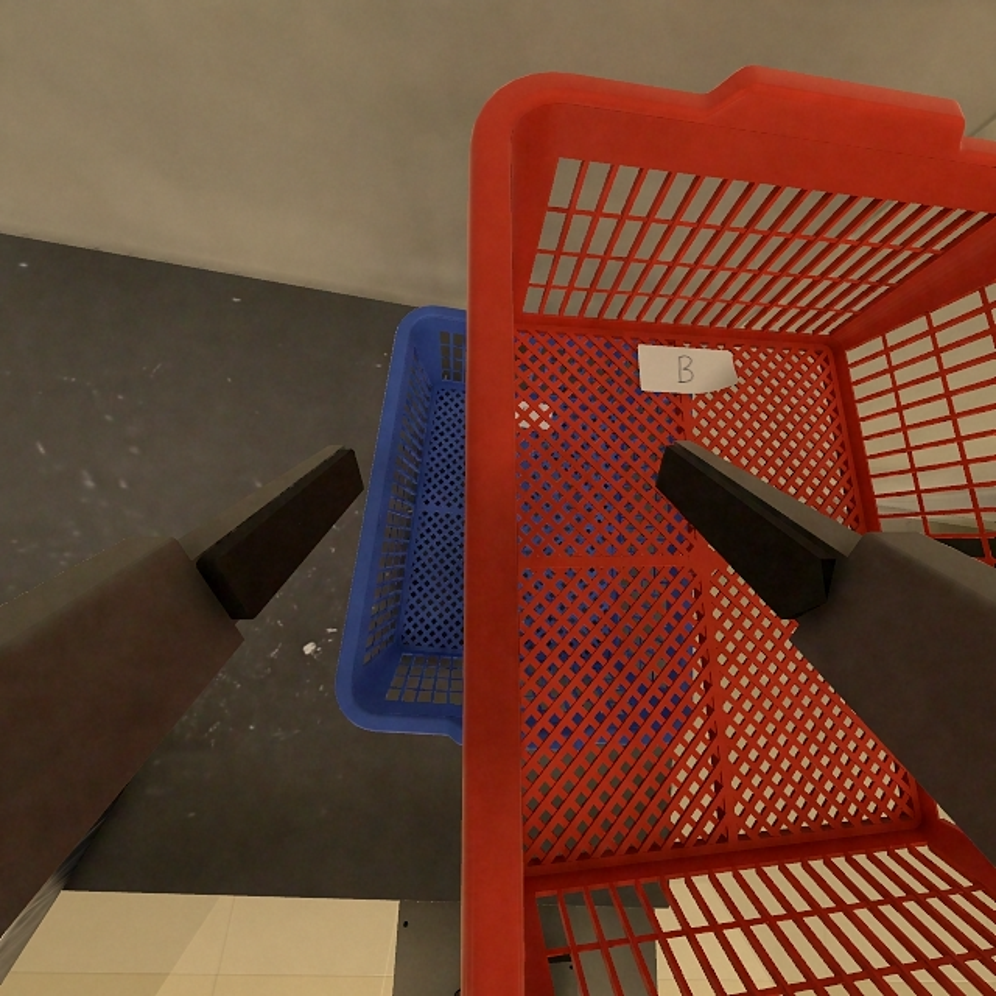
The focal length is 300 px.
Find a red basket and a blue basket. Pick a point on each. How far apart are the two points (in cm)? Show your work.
Red basket: pixel (495, 937), depth ≈ 6.3 cm
Blue basket: pixel (364, 697), depth ≈ 22.1 cm
Gap across the image ≈ 11.1 cm
Depth gap = 22.1 − 6.3 = 15.8 cm
Total distance = √(gap across the image² + depth gap²) = √(11.1² + 15.8²) = 19.3 cm
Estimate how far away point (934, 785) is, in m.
0.032
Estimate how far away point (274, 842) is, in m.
0.275
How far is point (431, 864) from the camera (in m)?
0.284
